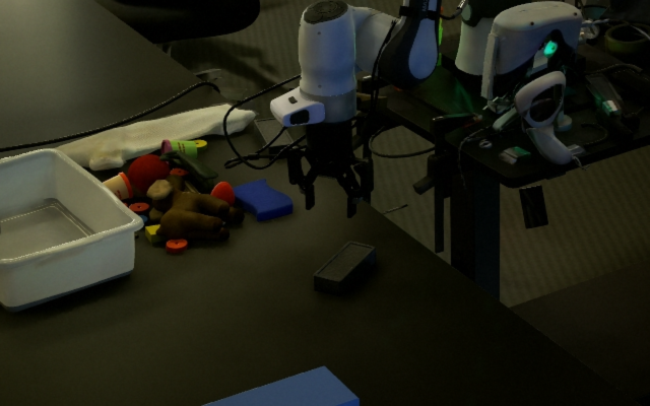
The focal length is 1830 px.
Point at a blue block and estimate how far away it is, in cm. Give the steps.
Pixel: (257, 200)
Endpoints: (238, 206), (285, 194)
Apparent size = √((285 - 238)² + (206 - 194)²) = 49 px
Real size ≈ 8.3 cm
Depth = focal length × real size / apparent size = 1830 × 8.3 / 49 = 310.0 cm
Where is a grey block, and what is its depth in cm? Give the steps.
Pixel: (351, 257)
Endpoints: (333, 256), (357, 281)
Apparent size = √((357 - 333)² + (281 - 256)²) = 35 px
Real size ≈ 5.8 cm
Depth = focal length × real size / apparent size = 1830 × 5.8 / 35 = 303.3 cm
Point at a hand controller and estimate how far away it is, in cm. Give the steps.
Pixel: (539, 118)
Endpoints: (538, 78), (545, 159)
Apparent size = √((545 - 538)² + (159 - 78)²) = 81 px
Real size ≈ 14.3 cm
Depth = focal length × real size / apparent size = 1830 × 14.3 / 81 = 323.1 cm
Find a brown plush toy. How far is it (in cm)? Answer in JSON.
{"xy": [184, 210], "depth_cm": 306.5}
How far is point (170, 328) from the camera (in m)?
2.816
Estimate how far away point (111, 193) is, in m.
3.023
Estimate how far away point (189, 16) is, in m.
4.823
